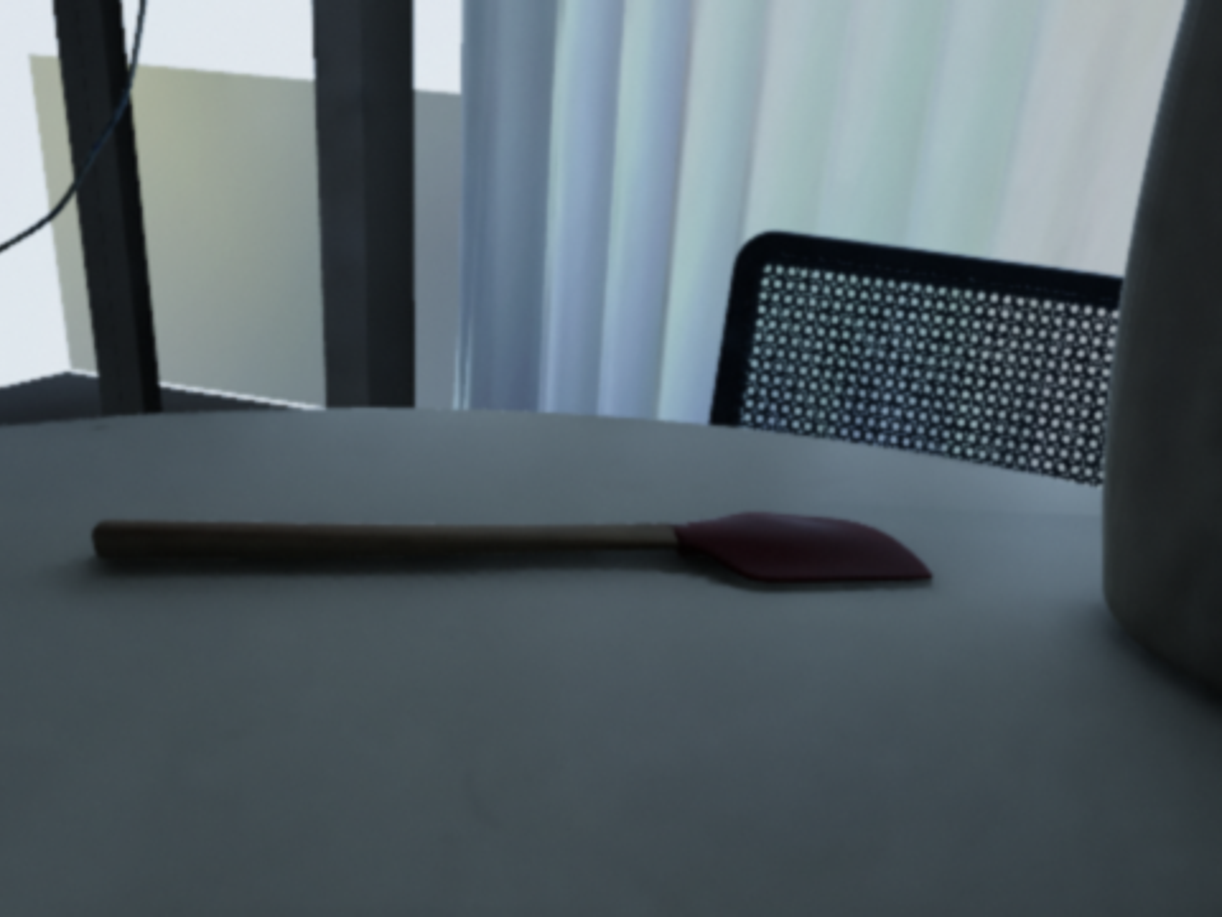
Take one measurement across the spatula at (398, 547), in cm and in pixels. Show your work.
True span: about 32.1 cm
Opposite edges: (94, 547), (905, 547)
Span in the image = 905 - 94 = 811 px
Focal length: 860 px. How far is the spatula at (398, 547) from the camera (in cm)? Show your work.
Depth = focal length * true span / span in the image = 860 * 32.1 / 811 = 34.0 cm
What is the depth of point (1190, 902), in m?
0.207
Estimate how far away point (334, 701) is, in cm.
25.2
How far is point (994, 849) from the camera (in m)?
0.219
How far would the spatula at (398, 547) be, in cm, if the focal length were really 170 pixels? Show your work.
Depth = focal length * true span / span in the image = 170 * 32.1 / 811 = 6.7 cm
